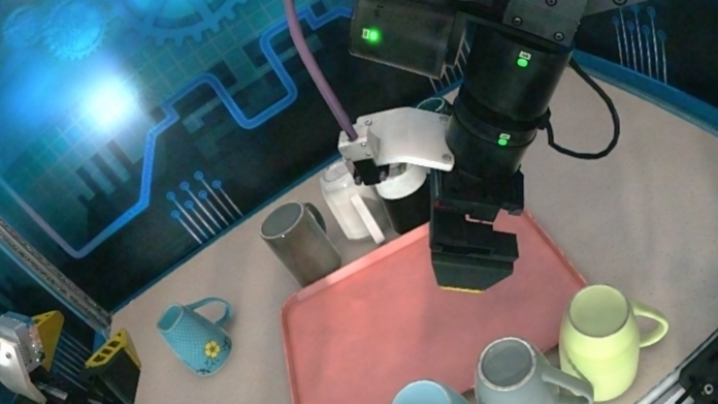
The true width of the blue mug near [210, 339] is 4.5 inches.
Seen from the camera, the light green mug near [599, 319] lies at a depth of 13.6 inches.
